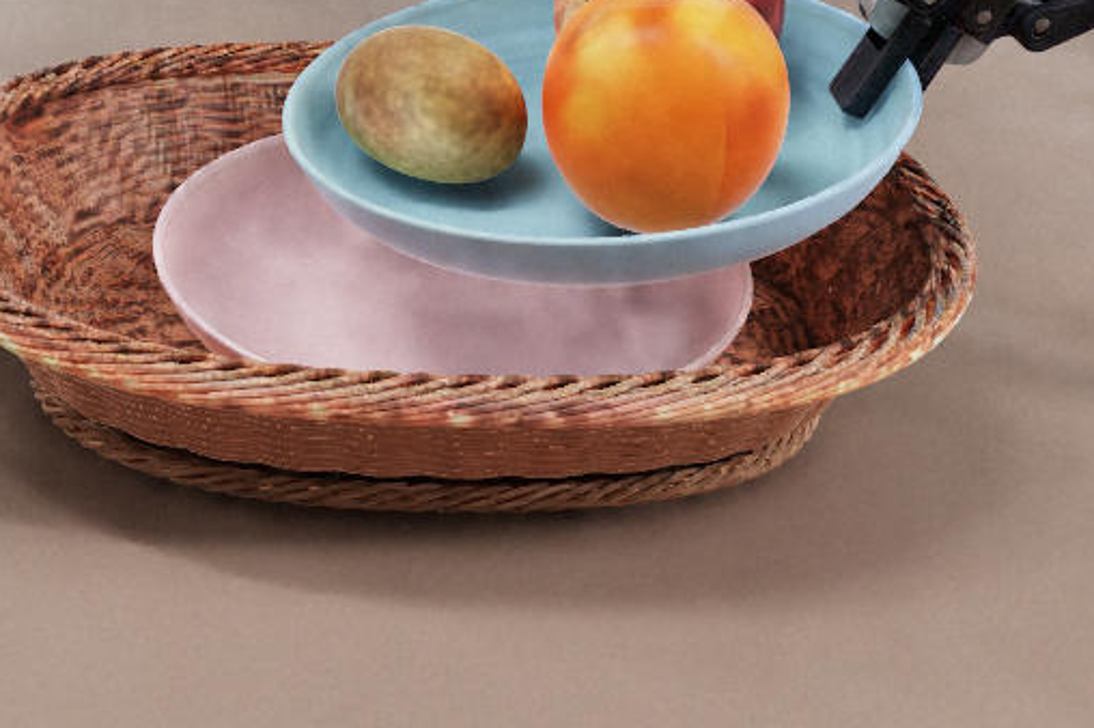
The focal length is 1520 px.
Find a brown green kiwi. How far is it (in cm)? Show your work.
Position in the image: (466, 123)
Opposite edges: (338, 72), (525, 134)
Size in pixels = sqrt((525 - 338)^2 + (134 - 72)^2) = 197 px
Actual size ≈ 6.4 cm
Depth = focal length * actual size / size in pixels = 1520 * 6.4 / 197 = 49.4 cm
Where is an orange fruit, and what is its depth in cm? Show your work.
Position in the image: (670, 126)
Opposite edges: (540, 106), (788, 106)
Size in pixels = 788 - 540 = 248 px
Actual size ≈ 7.0 cm
Depth = focal length * actual size / size in pixels = 1520 * 7.0 / 248 = 42.9 cm
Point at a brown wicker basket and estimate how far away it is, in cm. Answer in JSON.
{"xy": [72, 199], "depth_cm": 55.2}
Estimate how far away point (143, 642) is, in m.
0.408
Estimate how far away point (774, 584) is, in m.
0.446
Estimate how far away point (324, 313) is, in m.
0.512
